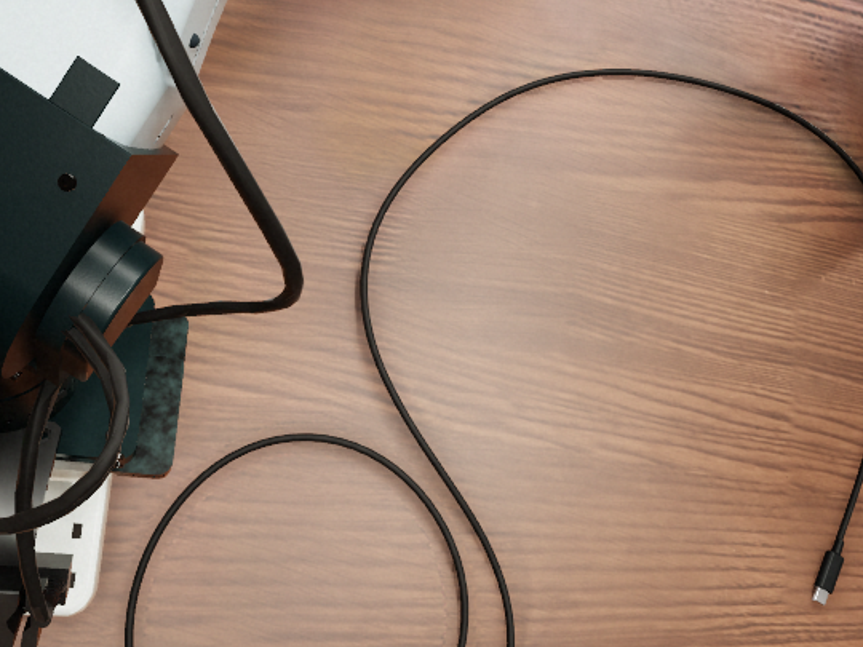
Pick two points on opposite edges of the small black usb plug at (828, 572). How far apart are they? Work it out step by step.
Physical size ≈ 3.9 cm
Edge pixels: (818, 602), (840, 539)
Size in pixels = √((840 - 818)² + (602 - 539)²) = 67 px
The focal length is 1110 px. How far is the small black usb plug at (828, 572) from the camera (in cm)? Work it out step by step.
Distance from the camera = focal length × physical size / size in pixels = 1110 × 3.9 / 67 = 64.6 cm
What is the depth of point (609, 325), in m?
0.642
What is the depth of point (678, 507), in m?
0.628
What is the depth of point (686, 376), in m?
0.648
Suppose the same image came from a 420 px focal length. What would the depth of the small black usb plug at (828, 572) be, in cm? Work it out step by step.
Distance from the camera = focal length × physical size / size in pixels = 420 × 3.9 / 67 = 24.4 cm
